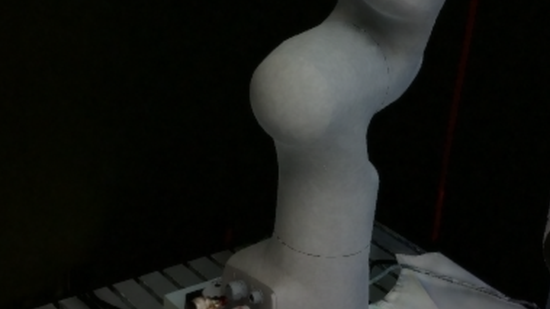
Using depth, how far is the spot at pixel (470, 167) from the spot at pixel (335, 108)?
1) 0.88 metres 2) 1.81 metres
1
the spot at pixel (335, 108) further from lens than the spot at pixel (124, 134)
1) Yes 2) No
2
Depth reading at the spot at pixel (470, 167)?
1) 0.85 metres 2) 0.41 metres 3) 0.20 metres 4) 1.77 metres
4
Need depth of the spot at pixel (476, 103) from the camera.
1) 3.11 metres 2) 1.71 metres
2
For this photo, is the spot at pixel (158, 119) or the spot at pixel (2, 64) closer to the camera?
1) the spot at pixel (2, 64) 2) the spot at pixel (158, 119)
1
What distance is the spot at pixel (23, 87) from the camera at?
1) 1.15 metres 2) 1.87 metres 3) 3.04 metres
1
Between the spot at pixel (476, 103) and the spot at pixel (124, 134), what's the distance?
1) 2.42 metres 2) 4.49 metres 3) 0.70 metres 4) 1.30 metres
3
